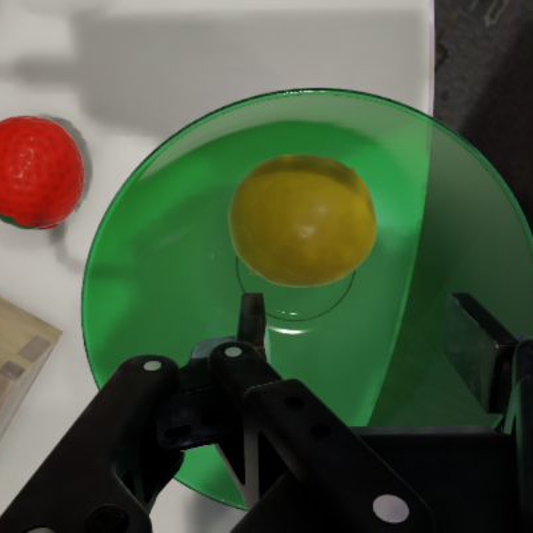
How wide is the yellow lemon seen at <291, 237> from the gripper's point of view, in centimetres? 5.8 centimetres
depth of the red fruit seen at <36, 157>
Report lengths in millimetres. 196 millimetres
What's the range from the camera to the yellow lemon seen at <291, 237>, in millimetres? 184 millimetres
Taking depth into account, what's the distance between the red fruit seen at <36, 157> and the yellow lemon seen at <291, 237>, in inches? 4.1 inches
